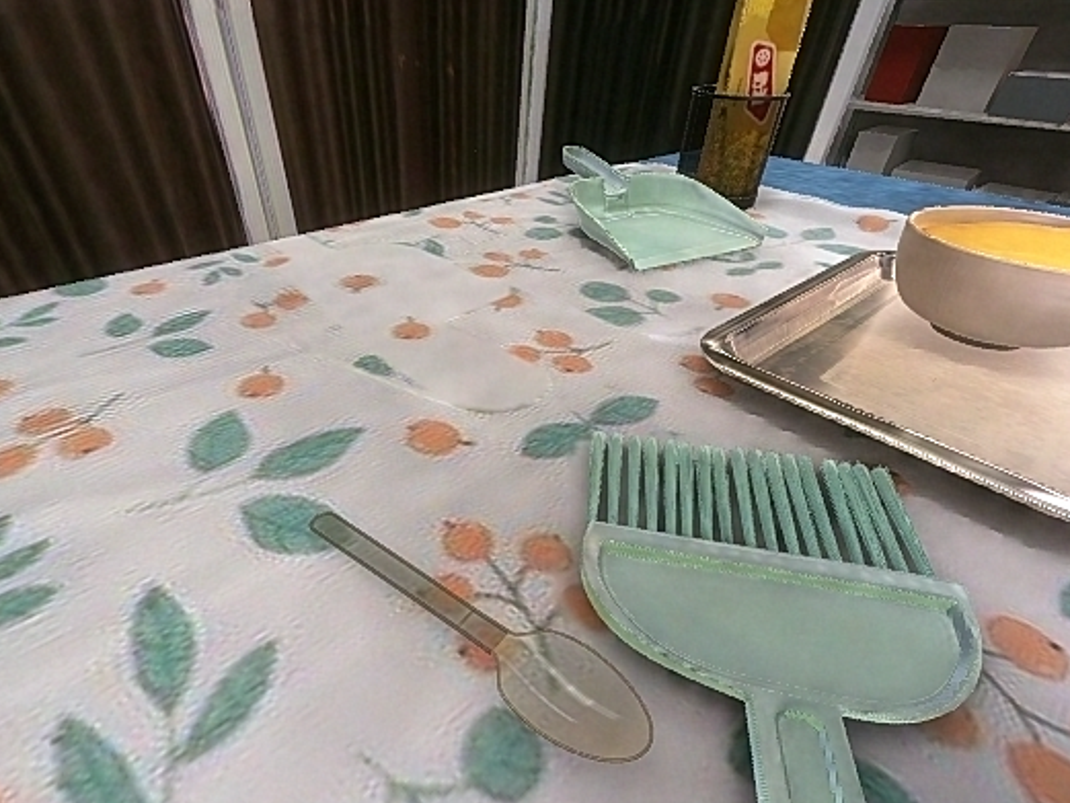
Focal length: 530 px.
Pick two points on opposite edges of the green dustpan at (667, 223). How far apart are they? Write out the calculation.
Actual span ~ 14.9 cm
Opposite edges: (573, 198), (751, 247)
Span in the image = sqrt((751 - 573)**2 + (247 - 198)**2) = 185 px
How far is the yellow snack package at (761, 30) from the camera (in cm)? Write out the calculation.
Actual span ~ 5.7 cm
Opposite edges: (731, 23), (800, 39)
Span in the image = sqrt((800 - 731)**2 + (39 - 23)**2) = 71 px
Depth = focal length * actual span / span in the image = 530 * 5.7 / 71 = 42.5 cm
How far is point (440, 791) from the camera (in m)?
0.130
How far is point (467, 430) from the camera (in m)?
0.242
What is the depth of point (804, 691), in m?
0.144
